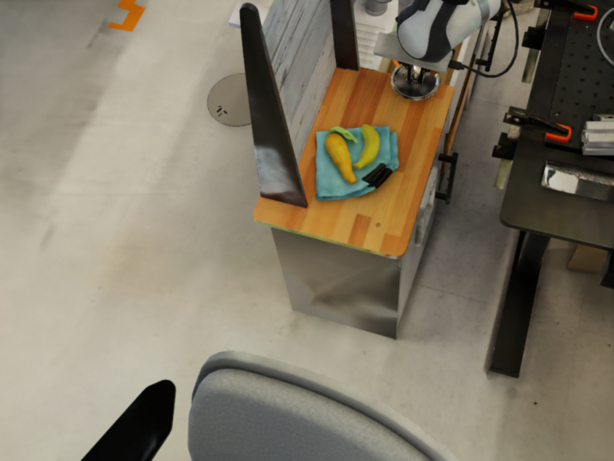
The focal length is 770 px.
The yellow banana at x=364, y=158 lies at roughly 1.44 meters from the camera.
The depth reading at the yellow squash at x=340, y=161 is 1.43 meters.
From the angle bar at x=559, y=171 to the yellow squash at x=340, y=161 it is 0.40 meters.
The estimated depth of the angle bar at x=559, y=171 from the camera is 1.21 meters.
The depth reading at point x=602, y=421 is 1.77 meters.
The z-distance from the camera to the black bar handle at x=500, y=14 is 2.13 meters.
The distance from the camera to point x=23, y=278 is 2.07 meters.
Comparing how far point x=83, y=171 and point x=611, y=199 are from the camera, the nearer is point x=611, y=199.
